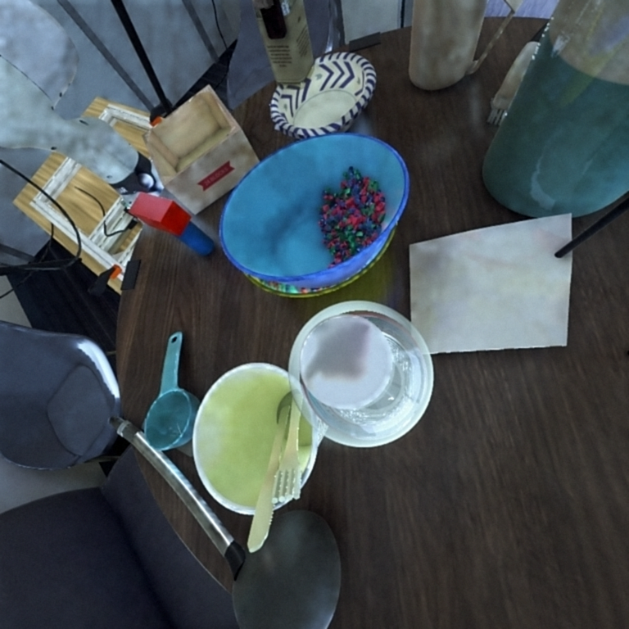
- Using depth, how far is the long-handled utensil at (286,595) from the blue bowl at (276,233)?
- My estimate is 31.6 cm.
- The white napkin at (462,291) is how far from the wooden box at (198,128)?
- ~47.3 cm
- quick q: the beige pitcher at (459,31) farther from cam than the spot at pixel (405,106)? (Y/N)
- N
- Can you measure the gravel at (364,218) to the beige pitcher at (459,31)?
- Just about 25.2 cm.
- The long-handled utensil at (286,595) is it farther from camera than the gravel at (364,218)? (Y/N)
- N
